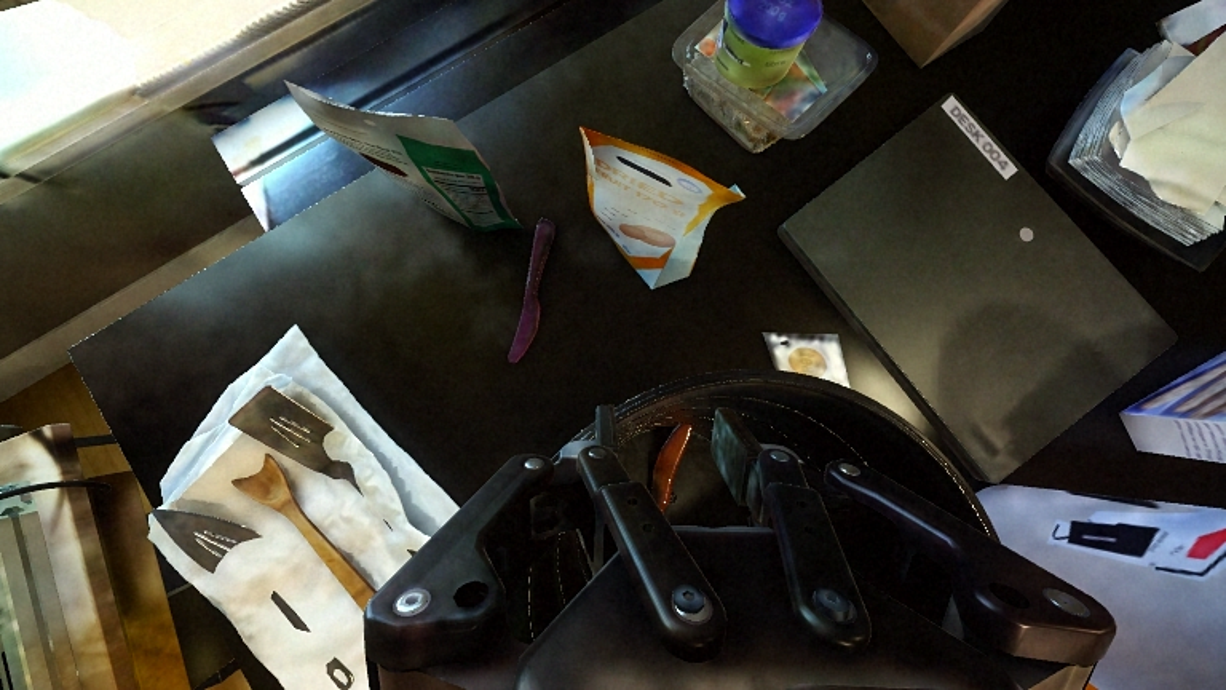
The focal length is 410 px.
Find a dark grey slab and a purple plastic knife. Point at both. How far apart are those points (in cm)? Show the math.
Dark grey slab: pixel (1038, 342), depth ~ 47.5 cm
Purple plastic knife: pixel (546, 235), depth ~ 49.2 cm
Gap in the image plane ~ 59.0 cm
Depth gap = 49.2 - 47.5 = 1.7 cm
Straight-line distance = sqrt(gap in the image plane**2 + depth gap**2) = sqrt(59.0**2 + 1.7**2) = 59.0 cm
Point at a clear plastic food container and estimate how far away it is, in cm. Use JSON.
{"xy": [747, 138], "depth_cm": 50.1}
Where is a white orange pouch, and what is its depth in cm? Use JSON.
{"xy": [647, 184], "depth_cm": 35.8}
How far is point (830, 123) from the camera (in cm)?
52.4
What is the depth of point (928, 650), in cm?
6.9
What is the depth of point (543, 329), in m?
0.49
